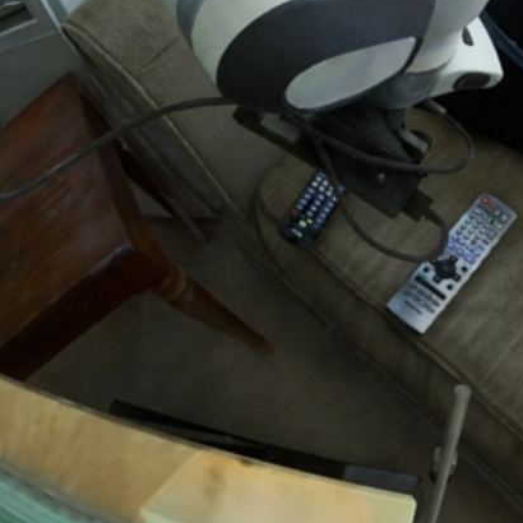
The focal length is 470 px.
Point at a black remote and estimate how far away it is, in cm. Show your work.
Location: (291, 226)
Edges: (293, 200), (327, 223)
Span in pixels = sqrt((327 - 293)^2 + (223 - 200)^2) = 41 px
Physical span: about 4.8 cm
Distance from the camera = focal length * physical span / span in pixels = 470 * 4.8 / 41 = 55.0 cm
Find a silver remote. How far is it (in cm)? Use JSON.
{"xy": [429, 292], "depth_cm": 49.9}
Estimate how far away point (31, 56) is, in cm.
57.7
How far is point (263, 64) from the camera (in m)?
0.173
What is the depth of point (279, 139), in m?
0.297
